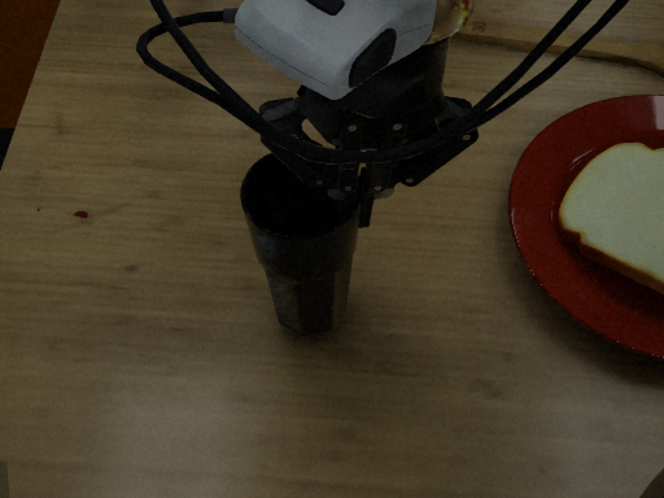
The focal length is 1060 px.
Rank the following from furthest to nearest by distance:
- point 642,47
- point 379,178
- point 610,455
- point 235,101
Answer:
1. point 642,47
2. point 610,455
3. point 379,178
4. point 235,101

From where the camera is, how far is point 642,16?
96.7 cm

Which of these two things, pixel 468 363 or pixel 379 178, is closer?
pixel 379 178

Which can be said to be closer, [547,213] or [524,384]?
[524,384]

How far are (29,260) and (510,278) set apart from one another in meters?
0.36

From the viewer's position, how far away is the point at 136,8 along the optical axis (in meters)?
0.97

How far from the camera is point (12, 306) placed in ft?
2.56

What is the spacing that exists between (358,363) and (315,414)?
0.05 m

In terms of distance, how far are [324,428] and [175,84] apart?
1.154ft

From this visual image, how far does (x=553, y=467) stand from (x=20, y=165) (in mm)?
480

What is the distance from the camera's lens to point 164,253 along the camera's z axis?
80.8cm

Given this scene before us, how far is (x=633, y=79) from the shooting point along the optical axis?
3.014ft

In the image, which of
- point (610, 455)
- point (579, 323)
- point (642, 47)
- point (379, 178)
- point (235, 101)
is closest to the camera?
point (235, 101)

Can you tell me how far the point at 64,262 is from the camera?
80.3 cm

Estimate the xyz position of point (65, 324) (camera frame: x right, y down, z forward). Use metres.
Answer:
(-0.194, 0.055, 0.770)

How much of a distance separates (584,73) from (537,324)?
0.27m

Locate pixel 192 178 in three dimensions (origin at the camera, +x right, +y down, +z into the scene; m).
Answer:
(-0.112, -0.057, 0.852)

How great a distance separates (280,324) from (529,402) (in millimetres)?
186

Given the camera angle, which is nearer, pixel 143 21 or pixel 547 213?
pixel 547 213

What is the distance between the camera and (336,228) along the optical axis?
2.127 ft

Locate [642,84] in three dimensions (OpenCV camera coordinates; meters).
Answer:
(0.269, -0.142, 0.915)

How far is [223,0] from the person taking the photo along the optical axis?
3.209 feet

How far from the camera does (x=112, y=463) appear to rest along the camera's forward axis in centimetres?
70.6
